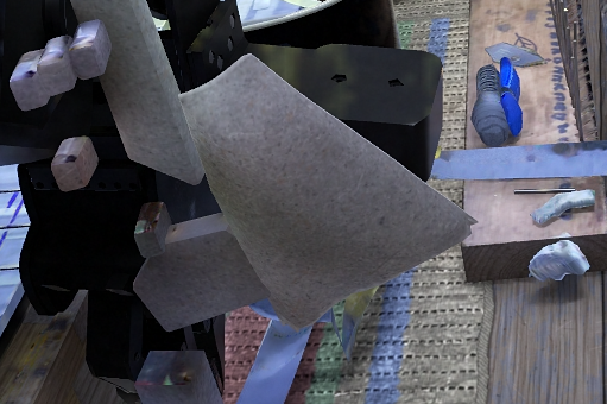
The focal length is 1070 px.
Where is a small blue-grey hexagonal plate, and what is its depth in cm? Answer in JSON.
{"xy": [528, 58], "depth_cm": 64.4}
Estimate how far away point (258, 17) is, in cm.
59.1
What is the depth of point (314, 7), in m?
0.590
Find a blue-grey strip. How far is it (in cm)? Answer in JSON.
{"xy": [489, 159], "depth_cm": 55.8}
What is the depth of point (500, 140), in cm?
57.1
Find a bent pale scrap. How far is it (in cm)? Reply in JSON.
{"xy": [573, 201], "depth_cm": 51.8}
